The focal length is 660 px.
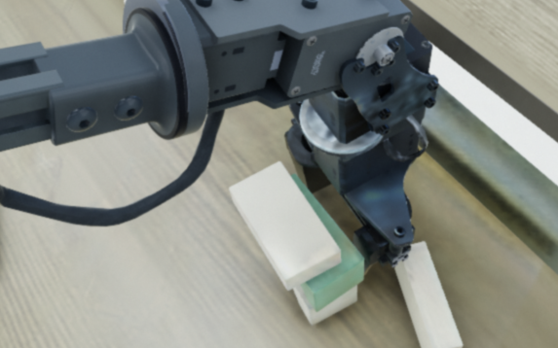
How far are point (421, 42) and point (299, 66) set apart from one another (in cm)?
7.2

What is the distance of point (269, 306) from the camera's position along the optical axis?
1.227 feet

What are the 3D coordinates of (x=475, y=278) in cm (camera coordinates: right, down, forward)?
(11.0, 5.9, 37.1)

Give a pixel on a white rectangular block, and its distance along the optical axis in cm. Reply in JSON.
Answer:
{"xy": [421, 302], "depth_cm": 33.6}

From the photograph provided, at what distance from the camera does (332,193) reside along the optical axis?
1.334 ft

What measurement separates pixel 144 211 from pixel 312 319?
0.150m

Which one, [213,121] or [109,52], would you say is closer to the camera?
[109,52]

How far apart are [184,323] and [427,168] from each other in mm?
173

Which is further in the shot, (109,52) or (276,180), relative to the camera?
(276,180)

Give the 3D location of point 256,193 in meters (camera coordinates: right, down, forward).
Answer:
(-0.011, 0.010, 0.328)

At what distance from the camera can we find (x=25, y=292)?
1.289 ft

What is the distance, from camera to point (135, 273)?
1.287 feet

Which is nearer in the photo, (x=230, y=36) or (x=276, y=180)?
(x=230, y=36)

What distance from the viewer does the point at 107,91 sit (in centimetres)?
18.4

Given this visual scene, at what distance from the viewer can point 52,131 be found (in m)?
0.186

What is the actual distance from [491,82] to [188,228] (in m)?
0.202

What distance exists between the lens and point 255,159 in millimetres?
424

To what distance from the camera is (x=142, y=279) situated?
390mm
